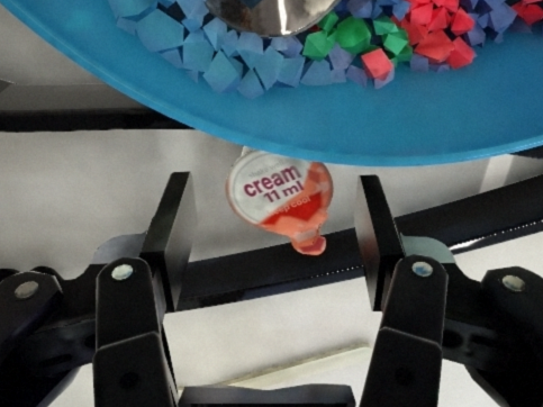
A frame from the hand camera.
What is the two-direction offset between the gripper axis and the spot at [399, 222]?
Answer:
4.8 cm to the right and 2.7 cm down
What is the two-direction offset between the gripper axis and the spot at [291, 345]?
Answer:
0.6 cm to the right and 11.8 cm down
Does the TCP fall short of the spot at [291, 345] after 6 cm along its heading?
Answer:
no
